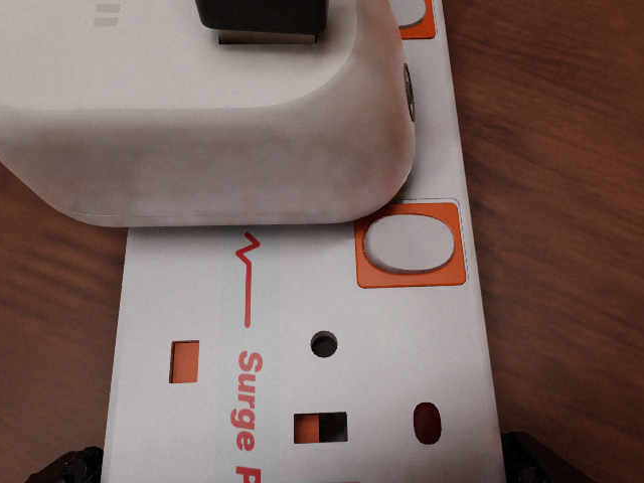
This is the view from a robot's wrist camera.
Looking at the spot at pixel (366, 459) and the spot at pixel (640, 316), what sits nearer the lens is the spot at pixel (366, 459).
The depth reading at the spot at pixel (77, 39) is 70 mm.
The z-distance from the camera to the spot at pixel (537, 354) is 119 mm.
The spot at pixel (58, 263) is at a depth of 135 mm.
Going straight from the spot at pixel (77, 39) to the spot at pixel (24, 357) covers 87 mm.
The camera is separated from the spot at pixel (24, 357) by 128 mm.
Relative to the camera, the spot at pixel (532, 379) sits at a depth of 117 mm.
